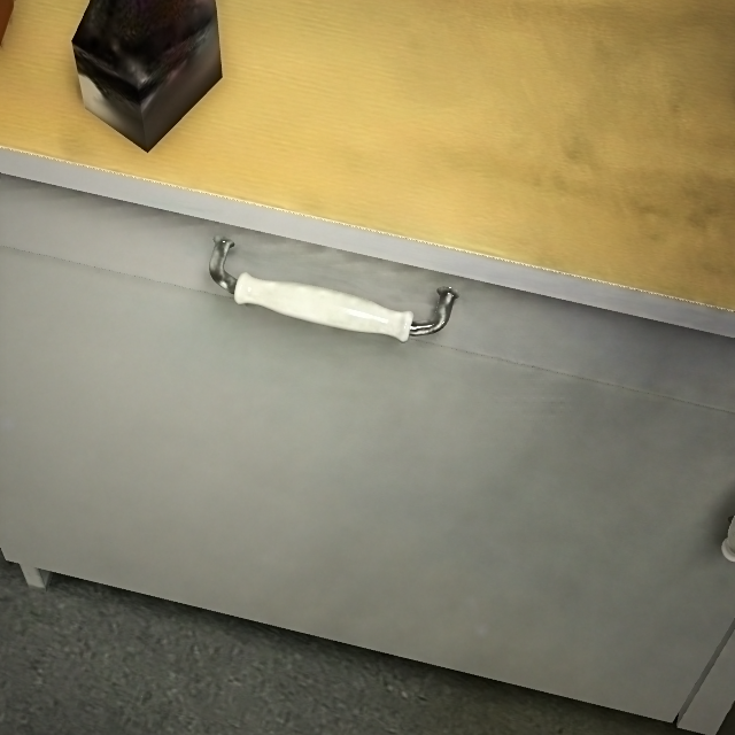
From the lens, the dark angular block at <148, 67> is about 0.99 m away.
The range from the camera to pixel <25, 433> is 1.48 m.
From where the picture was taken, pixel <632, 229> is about 1.03 m away.
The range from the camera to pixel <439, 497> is 1.40 m.
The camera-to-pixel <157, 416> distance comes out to 1.39 m.
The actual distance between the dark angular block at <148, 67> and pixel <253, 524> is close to 0.61 m.
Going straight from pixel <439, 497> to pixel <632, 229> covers 0.41 m.
